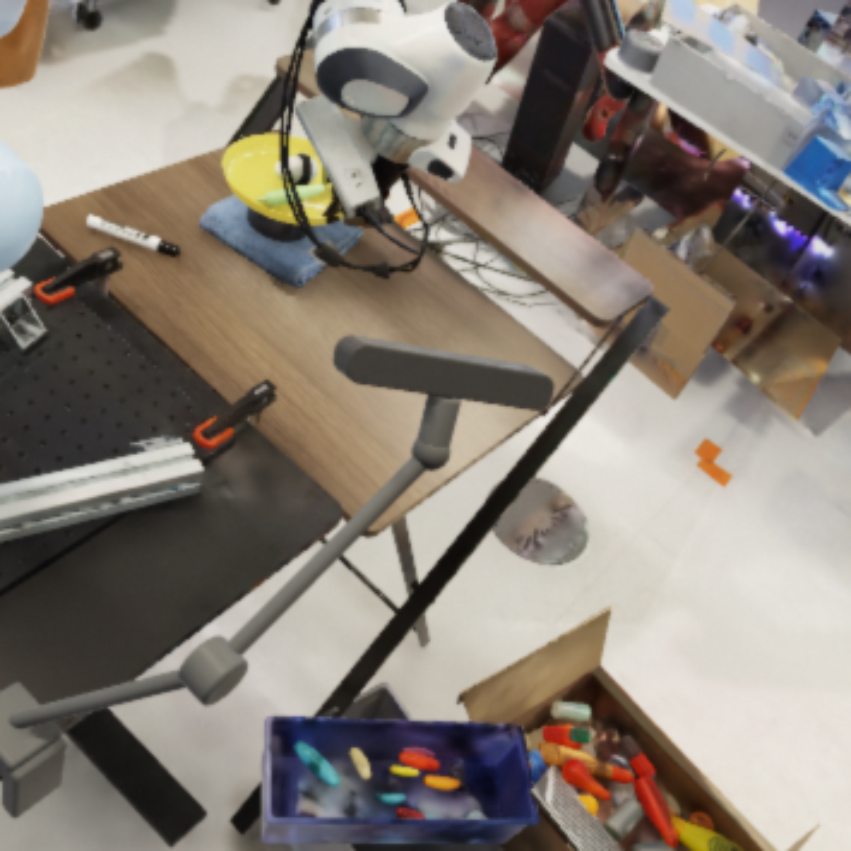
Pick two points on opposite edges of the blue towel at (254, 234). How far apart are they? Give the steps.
Actual span ≈ 17.0 cm
Opposite edges: (209, 208), (319, 273)
Span in the image = √((319 − 209)² + (273 − 208)²) = 128 px
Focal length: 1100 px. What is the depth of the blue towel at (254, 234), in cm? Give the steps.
Depth = focal length × actual span / span in the image = 1100 × 17.0 / 128 = 146.1 cm
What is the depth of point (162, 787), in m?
1.644
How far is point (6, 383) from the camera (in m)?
1.168
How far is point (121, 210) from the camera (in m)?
1.476
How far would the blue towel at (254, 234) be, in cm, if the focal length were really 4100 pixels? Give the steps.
Depth = focal length × actual span / span in the image = 4100 × 17.0 / 128 = 544.5 cm
